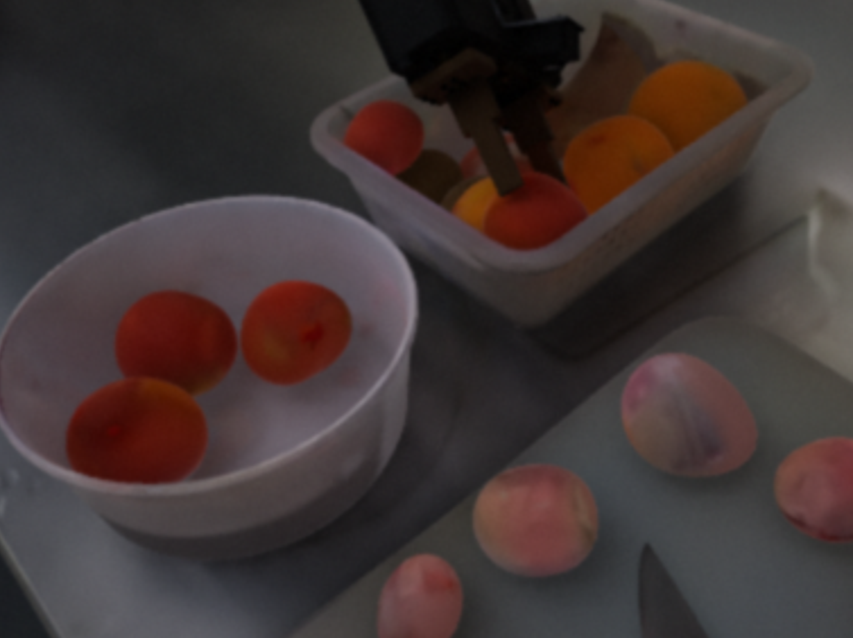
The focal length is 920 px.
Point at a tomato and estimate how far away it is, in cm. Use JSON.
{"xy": [200, 331], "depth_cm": 45.5}
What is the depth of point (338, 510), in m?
0.424
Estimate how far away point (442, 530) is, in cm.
39.5
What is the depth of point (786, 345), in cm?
47.0
